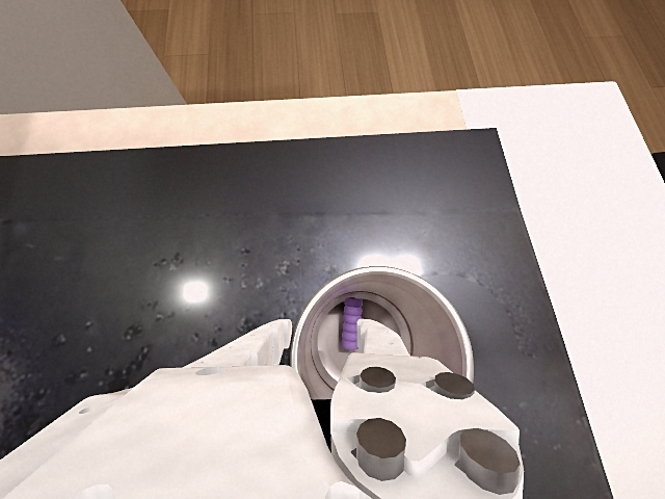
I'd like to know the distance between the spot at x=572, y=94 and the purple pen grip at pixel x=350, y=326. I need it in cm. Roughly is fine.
37 cm
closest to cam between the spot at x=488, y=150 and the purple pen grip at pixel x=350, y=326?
the purple pen grip at pixel x=350, y=326
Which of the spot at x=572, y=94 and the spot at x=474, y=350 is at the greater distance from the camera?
the spot at x=572, y=94
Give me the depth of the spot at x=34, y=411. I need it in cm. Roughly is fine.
20 cm
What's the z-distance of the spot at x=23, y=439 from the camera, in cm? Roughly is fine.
19 cm
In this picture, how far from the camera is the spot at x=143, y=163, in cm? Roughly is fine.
26 cm
